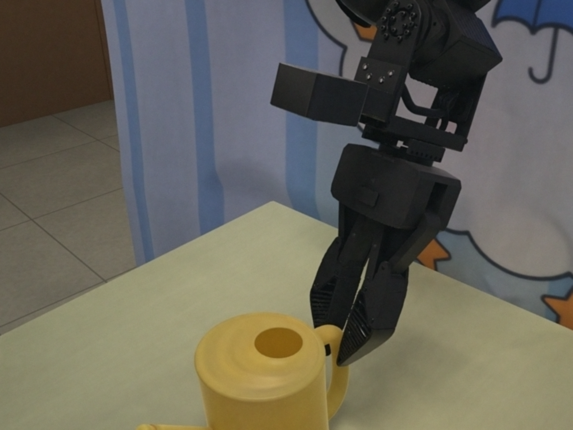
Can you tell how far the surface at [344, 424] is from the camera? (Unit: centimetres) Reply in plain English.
The estimated depth of the surface at [344, 424] from the camera is 54.8 cm.
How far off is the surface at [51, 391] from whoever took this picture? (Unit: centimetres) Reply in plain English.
The distance between the lens and the surface at [51, 391] is 59.3 cm.
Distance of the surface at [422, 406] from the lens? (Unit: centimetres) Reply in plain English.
The surface at [422, 406] has a depth from the camera of 56.5 cm.
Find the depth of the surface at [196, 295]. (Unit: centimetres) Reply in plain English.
In camera coordinates, the surface at [196, 295] has a depth of 72.5 cm.
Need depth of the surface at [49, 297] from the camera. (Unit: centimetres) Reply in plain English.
The depth at the surface at [49, 297] is 200.5 cm.
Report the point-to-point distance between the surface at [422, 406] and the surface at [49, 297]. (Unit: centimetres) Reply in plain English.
The 3D distance between the surface at [422, 406] and the surface at [49, 297] comes to 169.2 cm.
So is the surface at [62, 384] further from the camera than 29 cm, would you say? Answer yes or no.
Yes.
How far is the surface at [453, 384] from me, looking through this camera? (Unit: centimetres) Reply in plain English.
The distance between the lens and the surface at [453, 384] is 58.7 cm.
